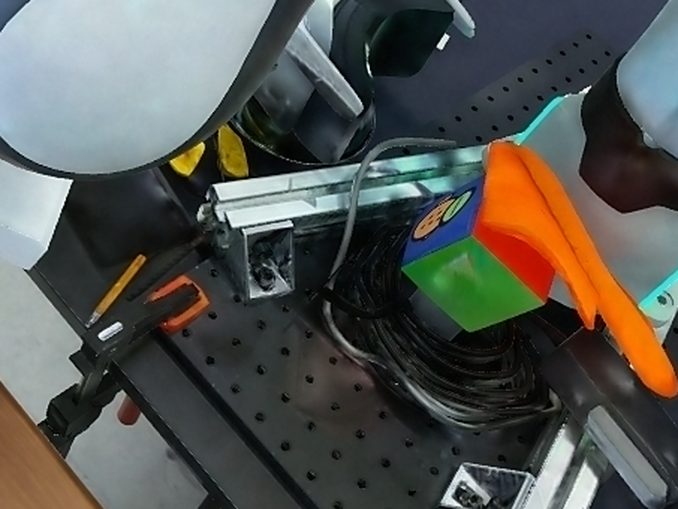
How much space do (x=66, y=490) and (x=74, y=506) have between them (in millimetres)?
11

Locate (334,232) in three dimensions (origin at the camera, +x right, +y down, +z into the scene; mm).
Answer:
(-5, -16, 751)

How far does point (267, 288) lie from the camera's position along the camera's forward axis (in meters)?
0.711

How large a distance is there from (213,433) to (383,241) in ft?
0.649

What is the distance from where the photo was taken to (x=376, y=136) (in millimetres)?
863

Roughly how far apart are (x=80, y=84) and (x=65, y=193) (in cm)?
13.1

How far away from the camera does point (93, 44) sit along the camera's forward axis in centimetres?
22.6

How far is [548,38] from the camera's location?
3.417 ft

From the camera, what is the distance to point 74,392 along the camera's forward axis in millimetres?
670

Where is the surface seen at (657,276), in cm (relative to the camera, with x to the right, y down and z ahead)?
(21.9, 1.6, 72.3)

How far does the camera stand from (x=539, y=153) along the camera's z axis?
2.405 feet

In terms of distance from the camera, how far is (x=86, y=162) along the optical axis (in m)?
0.254

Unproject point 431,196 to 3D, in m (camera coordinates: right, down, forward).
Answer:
(0.068, -0.043, 0.773)

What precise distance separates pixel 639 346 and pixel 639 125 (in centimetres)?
13.8

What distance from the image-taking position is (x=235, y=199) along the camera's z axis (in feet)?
2.281

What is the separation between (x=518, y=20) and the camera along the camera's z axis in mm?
1040
